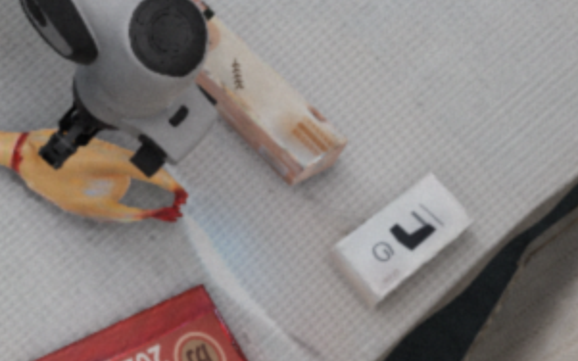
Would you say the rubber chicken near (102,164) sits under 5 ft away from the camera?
No

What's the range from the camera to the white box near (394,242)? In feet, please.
The camera is separated from the white box near (394,242) by 7.3 ft.

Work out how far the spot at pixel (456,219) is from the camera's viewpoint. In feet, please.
By my estimate, the spot at pixel (456,219) is 7.4 ft from the camera.

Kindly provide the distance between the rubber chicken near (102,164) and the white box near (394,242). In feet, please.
The Euclidean distance from the rubber chicken near (102,164) to the white box near (394,242) measures 1.0 ft.

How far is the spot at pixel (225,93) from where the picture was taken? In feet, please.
The camera sees the spot at pixel (225,93) at a depth of 7.3 ft.

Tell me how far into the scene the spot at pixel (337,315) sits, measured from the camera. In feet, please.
The spot at pixel (337,315) sits 7.4 ft from the camera.

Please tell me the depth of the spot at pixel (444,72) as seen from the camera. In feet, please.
Measured from the camera, the spot at pixel (444,72) is 7.7 ft away.

